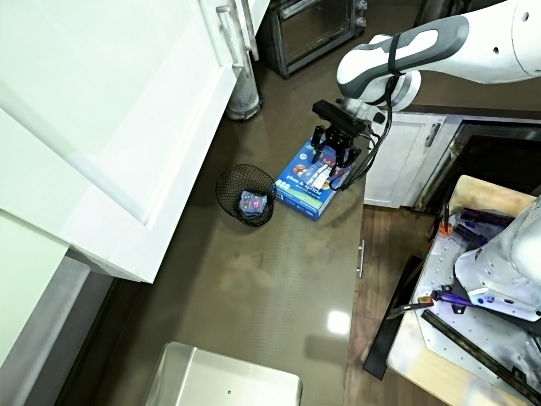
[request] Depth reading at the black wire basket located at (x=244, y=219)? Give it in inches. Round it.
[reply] 34 in
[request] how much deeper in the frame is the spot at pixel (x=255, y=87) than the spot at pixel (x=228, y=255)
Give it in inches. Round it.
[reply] 9 in
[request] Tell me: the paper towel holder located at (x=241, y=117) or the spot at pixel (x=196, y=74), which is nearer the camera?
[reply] the spot at pixel (x=196, y=74)
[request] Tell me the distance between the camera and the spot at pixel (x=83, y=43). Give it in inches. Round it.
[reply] 11 in
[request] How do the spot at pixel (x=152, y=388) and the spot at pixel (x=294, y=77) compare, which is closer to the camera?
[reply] the spot at pixel (x=152, y=388)
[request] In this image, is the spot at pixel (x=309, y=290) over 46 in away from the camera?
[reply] nope
